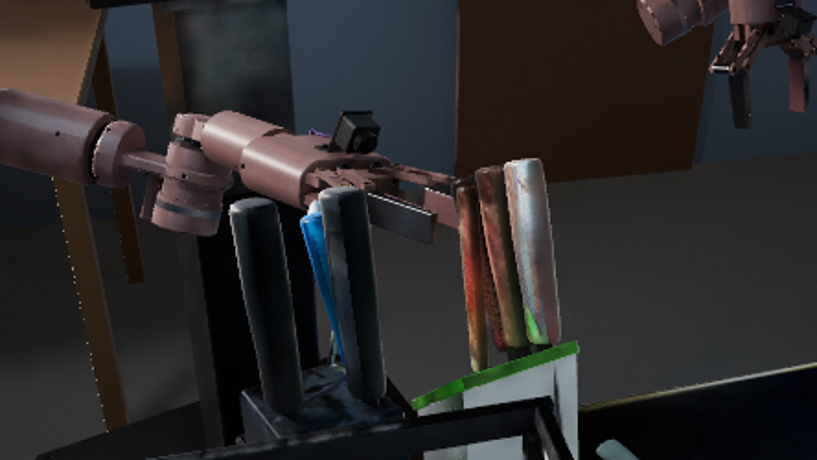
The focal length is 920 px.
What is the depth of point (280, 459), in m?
0.330
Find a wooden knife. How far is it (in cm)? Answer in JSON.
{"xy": [475, 315], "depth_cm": 54.5}
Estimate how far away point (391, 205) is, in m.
0.604
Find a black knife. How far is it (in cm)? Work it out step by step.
Location: (357, 324)
Edges: (340, 186), (372, 406)
Size in pixels = sqrt((372 - 340)^2 + (406 - 186)^2) = 222 px
True size ≈ 11.5 cm
Distance = focal length * true size / size in pixels = 920 * 11.5 / 222 = 47.7 cm
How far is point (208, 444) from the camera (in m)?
1.342
